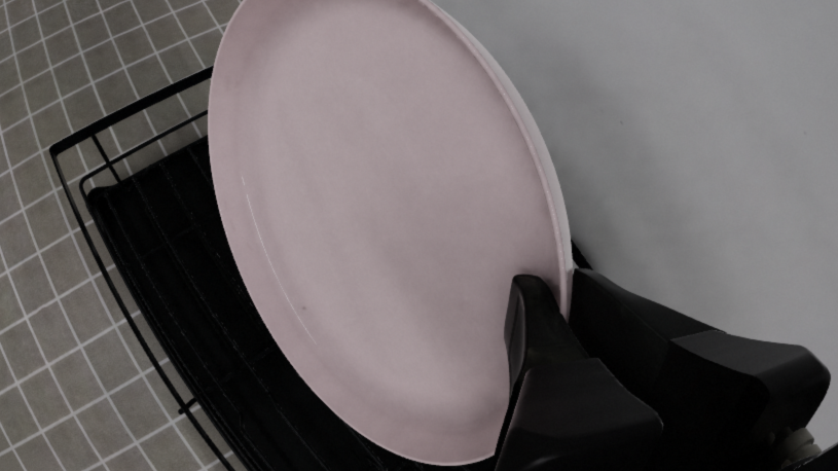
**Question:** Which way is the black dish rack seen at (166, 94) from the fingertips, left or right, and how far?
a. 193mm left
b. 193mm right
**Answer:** a

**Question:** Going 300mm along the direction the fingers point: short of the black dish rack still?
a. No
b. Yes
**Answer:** a

